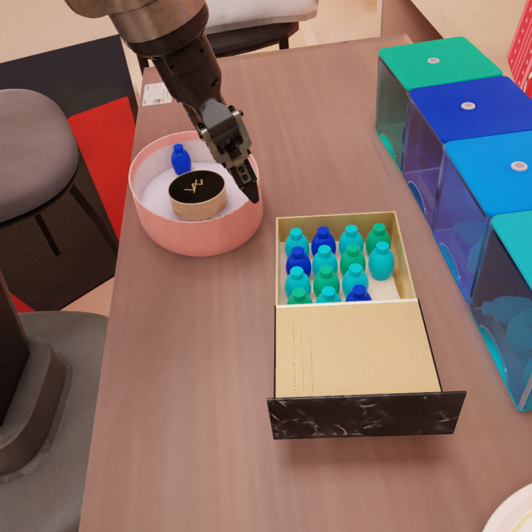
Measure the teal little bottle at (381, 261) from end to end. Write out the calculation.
Real size: about 4.3 cm
Endpoints: (381, 241), (381, 281)
Apparent size = 281 - 241 = 40 px
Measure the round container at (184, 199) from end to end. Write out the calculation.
Real size: about 7.1 cm
Endpoints: (169, 199), (226, 190)
Apparent size = sqrt((226 - 169)^2 + (199 - 190)^2) = 58 px
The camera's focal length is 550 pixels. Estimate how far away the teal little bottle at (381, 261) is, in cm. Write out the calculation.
Depth = focal length * real size / apparent size = 550 * 4.3 / 40 = 59.1 cm
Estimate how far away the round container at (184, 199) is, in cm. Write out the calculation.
Depth = focal length * real size / apparent size = 550 * 7.1 / 58 = 67.3 cm
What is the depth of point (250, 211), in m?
0.64
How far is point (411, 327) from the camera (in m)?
0.47
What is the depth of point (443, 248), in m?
0.62
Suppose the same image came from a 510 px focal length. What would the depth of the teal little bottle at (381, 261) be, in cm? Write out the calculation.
Depth = focal length * real size / apparent size = 510 * 4.3 / 40 = 54.8 cm
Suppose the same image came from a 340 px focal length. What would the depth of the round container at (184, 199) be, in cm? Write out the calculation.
Depth = focal length * real size / apparent size = 340 * 7.1 / 58 = 41.6 cm
